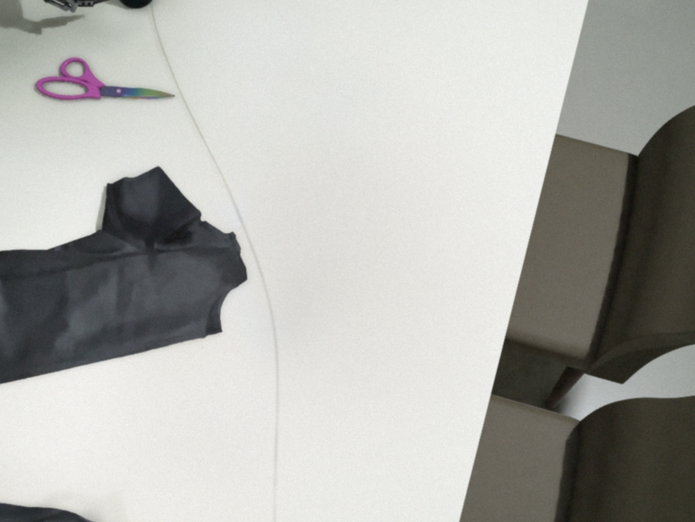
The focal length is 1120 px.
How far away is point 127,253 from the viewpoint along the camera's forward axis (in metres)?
1.82

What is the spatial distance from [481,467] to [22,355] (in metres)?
0.82

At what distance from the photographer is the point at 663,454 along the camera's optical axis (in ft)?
5.63

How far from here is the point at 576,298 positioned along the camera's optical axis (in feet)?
6.98

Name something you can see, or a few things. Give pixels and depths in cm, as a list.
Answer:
- purple handled scissors (137, 94): 193.0 cm

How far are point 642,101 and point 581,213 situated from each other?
773mm

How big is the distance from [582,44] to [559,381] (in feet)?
3.25

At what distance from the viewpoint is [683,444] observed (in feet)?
5.52

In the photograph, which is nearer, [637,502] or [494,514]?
[637,502]

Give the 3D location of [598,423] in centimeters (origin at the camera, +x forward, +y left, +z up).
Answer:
(192.3, -43.4, -28.1)

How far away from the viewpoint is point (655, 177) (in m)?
2.09

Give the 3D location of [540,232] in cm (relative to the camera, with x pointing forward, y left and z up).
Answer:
(217.7, -37.7, 5.6)

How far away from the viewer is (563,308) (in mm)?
2119

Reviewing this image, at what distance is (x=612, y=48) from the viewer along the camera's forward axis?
2896 millimetres

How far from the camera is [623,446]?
1807mm

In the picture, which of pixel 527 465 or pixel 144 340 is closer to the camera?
pixel 144 340

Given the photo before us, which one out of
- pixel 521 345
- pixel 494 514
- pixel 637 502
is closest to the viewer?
pixel 637 502

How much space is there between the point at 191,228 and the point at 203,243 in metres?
0.03
